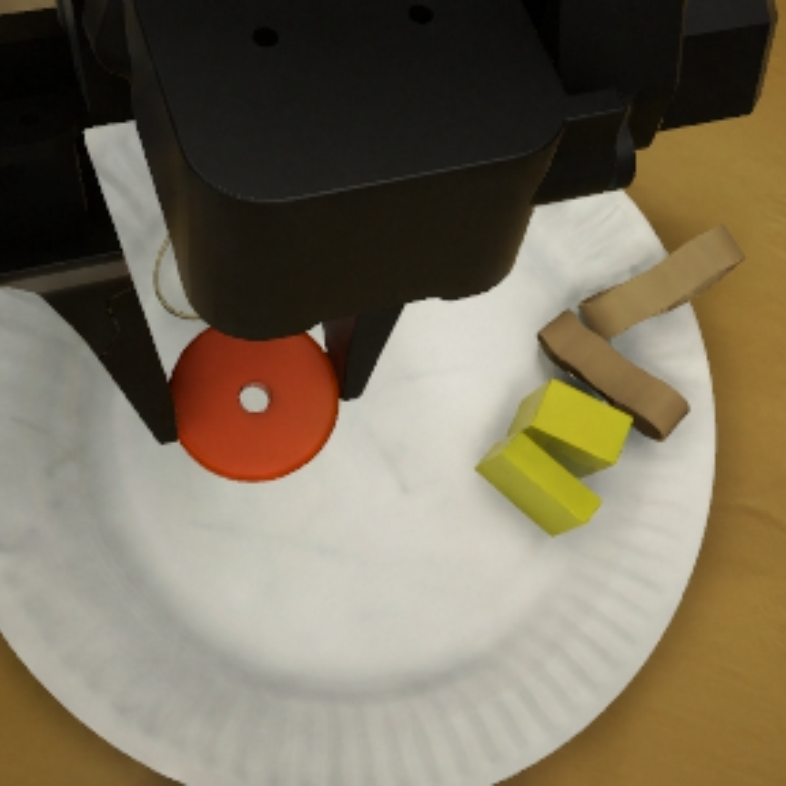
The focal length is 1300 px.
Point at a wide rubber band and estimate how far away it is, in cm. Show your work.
Pixel: (648, 416)
Endpoints: (548, 323), (676, 426)
Size in pixels = √((676 − 548)² + (426 − 323)²) = 164 px
Actual size ≈ 5.1 cm
Depth = focal length × actual size / size in pixels = 1300 × 5.1 / 164 = 40.4 cm
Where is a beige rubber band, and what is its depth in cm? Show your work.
Pixel: (620, 298)
Endpoints: (588, 327), (736, 244)
Size in pixels = √((736 − 588)² + (327 − 244)²) = 170 px
Actual size ≈ 5.1 cm
Depth = focal length × actual size / size in pixels = 1300 × 5.1 / 170 = 39.0 cm
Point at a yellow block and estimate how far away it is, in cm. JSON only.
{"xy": [569, 498], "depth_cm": 37.3}
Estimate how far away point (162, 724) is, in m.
0.35
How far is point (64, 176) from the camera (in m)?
0.20
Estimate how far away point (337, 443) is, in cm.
38.7
